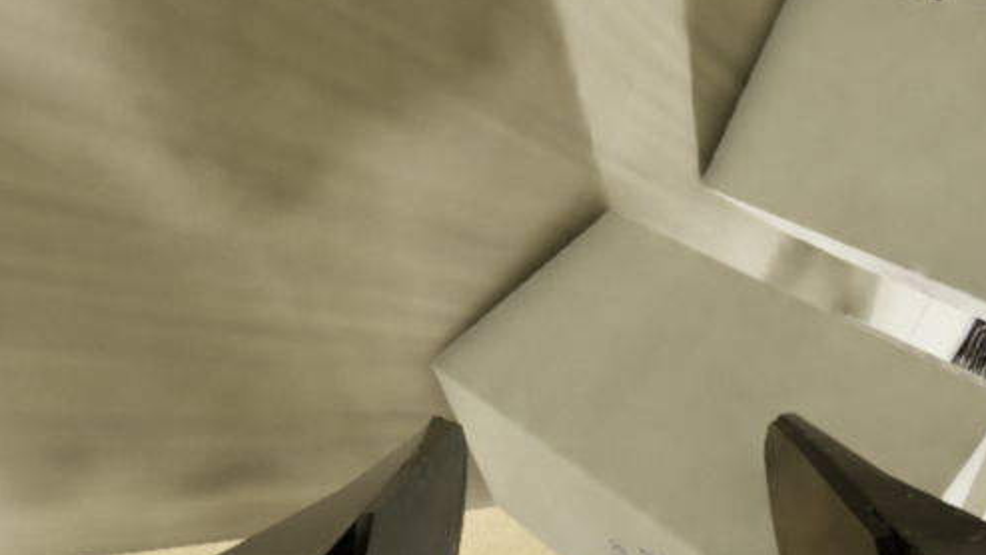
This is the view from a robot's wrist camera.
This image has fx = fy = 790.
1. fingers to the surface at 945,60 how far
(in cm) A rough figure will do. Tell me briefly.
22 centimetres in a straight line.
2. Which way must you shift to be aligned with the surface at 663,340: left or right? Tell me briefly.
Right, that's it.
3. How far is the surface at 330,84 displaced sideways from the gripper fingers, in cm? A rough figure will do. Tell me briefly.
Roughly 6 centimetres to the left.
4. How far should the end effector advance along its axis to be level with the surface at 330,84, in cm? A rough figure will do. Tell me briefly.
9 centimetres more.
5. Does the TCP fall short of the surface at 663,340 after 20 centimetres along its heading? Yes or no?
No.
